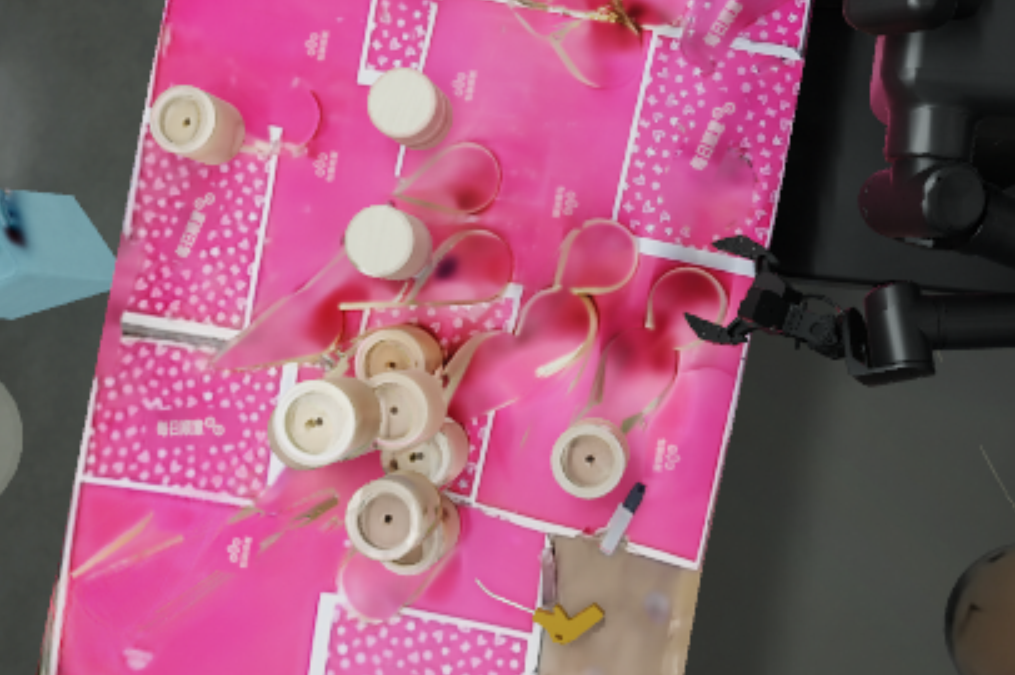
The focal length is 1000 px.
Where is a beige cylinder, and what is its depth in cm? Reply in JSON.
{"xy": [586, 473], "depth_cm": 167.3}
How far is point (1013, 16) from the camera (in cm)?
112.2
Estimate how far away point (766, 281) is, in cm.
141.9
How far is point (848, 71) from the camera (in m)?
2.07
